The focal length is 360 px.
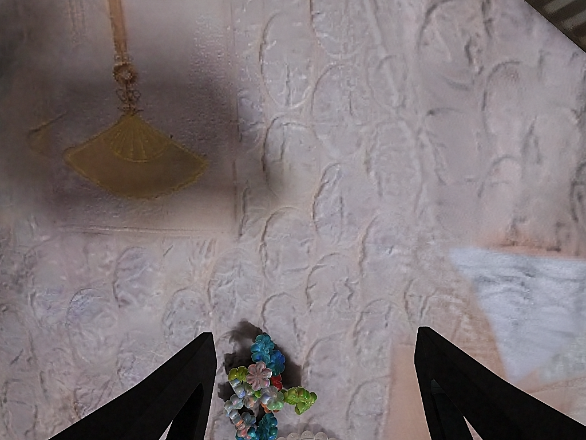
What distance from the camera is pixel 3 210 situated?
19.6cm

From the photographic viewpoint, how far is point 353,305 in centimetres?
19.5

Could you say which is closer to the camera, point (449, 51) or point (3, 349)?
point (449, 51)

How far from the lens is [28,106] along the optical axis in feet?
0.609

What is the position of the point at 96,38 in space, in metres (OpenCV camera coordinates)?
(-0.097, -0.090, 0.179)

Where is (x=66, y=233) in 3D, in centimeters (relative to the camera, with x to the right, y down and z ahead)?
(-12.4, 0.7, 19.6)

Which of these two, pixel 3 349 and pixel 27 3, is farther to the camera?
pixel 3 349

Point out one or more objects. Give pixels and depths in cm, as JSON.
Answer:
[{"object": "colourful flower bead bracelet", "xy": [269, 367], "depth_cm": 19.0}]

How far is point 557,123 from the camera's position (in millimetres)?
175

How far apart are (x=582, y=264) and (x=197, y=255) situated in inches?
7.93

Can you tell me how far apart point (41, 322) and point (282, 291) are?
138mm

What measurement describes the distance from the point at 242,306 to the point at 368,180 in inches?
3.80

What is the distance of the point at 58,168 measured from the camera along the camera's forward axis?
19.0 centimetres

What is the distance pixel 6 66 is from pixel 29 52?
0.015 metres

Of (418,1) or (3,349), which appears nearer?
(418,1)

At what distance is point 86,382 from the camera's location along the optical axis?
20.7 centimetres

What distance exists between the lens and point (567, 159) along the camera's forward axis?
178 millimetres

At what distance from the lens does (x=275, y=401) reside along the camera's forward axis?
17.5 centimetres
